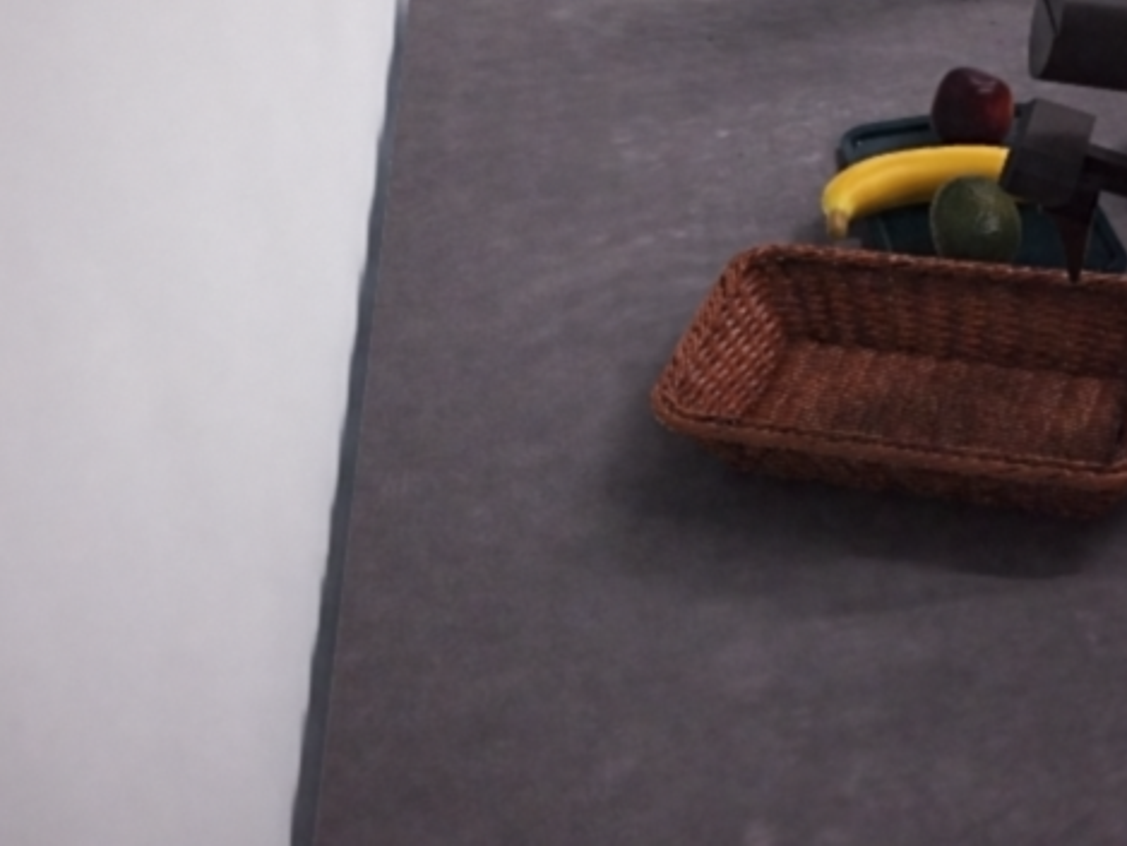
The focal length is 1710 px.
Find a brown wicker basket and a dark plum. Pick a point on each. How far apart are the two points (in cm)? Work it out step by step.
Brown wicker basket: at (919, 340), depth ≈ 111.6 cm
Dark plum: at (972, 111), depth ≈ 129.6 cm
Offset across the image ≈ 18.0 cm
Depth offset = 129.6 − 111.6 = 18.0 cm
Total distance = √(offset across the image² + depth offset²) = √(18.0² + 18.0²) = 25.5 cm
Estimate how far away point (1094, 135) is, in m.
1.344
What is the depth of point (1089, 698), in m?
0.870
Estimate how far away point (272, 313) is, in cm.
104.4
